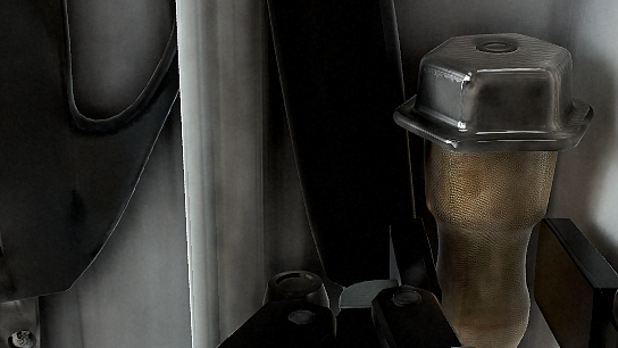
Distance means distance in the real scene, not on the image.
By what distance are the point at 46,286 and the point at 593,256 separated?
5.26 inches

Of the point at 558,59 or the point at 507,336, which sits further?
the point at 507,336

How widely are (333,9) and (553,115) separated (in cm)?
5.2

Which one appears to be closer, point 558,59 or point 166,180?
point 558,59

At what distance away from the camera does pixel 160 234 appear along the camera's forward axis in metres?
0.192

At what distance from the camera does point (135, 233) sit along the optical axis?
192 millimetres

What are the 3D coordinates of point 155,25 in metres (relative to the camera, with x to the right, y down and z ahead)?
(-0.038, -0.037, 0.175)

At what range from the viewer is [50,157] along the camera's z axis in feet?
0.555

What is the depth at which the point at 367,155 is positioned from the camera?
16.3cm

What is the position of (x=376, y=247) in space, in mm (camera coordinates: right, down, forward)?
(16, 18, 170)

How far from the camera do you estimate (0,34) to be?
15.4cm

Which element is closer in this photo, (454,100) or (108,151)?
(454,100)

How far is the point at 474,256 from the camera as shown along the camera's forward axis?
16.3cm

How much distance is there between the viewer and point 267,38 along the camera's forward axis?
0.568 ft

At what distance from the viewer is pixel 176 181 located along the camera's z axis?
0.187 metres

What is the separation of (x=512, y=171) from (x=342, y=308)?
1.91 inches

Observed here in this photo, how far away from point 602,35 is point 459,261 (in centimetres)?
6.1

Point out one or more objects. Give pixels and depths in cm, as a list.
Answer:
- scissors (34, 205): 17.3 cm
